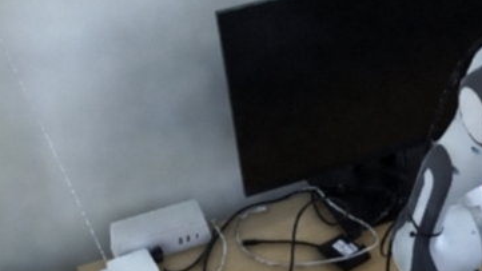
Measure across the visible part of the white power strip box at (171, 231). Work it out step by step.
Physical size ≈ 17.9 cm
Endpoints: (112, 249), (205, 222)
Size in the image = √((205 - 112)² + (249 - 222)²) = 97 px
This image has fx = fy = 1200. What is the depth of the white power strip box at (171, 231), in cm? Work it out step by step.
Distance = focal length × physical size / size in the image = 1200 × 17.9 / 97 = 221.4 cm
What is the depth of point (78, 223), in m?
2.289
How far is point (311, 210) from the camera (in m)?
2.342
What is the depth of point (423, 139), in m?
2.275
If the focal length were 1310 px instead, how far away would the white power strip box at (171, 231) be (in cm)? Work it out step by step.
Distance = focal length × physical size / size in the image = 1310 × 17.9 / 97 = 241.7 cm
